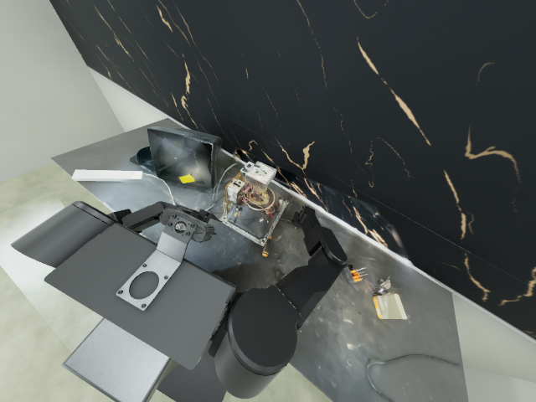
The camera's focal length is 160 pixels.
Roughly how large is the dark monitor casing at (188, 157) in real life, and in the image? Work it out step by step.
Actual span ≈ 35.5 cm
Endpoints: (150, 151), (215, 162)
Span in the image = √((215 − 150)² + (162 − 151)²) = 66 px
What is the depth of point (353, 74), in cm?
57.2
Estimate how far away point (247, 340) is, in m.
0.229
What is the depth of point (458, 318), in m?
1.025
